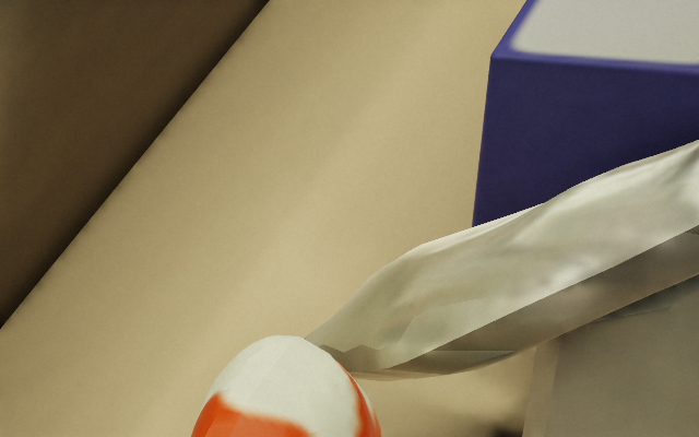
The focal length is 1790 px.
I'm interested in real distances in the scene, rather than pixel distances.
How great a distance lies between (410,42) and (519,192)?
144 millimetres

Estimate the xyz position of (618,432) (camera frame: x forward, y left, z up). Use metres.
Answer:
(0.456, -0.069, -0.054)

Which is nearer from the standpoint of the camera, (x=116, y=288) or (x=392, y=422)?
(x=392, y=422)

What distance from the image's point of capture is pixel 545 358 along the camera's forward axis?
451 millimetres

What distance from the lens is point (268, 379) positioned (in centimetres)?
39.1

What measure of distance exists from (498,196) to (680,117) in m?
0.071

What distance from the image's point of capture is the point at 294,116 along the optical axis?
0.610 m

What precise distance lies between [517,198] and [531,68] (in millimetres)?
48

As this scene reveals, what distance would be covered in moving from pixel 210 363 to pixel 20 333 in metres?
0.059

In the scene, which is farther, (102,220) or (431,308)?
(102,220)

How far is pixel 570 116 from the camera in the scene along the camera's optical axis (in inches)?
18.91

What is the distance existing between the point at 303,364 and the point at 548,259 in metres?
0.063

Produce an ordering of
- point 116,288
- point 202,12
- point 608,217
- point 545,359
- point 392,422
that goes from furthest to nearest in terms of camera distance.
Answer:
point 202,12 → point 116,288 → point 392,422 → point 545,359 → point 608,217

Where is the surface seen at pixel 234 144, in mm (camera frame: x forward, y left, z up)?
(599, 39, 25)

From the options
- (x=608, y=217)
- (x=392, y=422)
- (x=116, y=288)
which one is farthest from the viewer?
(x=116, y=288)

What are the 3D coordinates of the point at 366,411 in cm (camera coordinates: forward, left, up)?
(40.9, -0.4, -4.4)

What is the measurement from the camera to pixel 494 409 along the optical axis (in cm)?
52.4

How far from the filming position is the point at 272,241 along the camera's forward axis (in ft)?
1.865

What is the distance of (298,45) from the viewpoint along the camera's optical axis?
0.636 m

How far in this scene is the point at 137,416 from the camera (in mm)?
518

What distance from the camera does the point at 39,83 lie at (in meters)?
0.516

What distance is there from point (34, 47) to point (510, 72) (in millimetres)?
135

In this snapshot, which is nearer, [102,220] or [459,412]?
[459,412]
